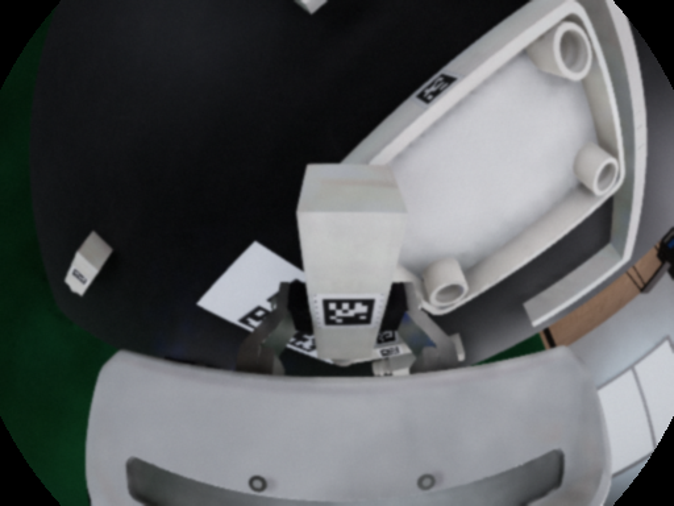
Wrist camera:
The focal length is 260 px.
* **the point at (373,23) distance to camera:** 3.5 inches
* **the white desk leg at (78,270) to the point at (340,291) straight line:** 10.9 inches
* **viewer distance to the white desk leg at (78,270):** 6.6 inches
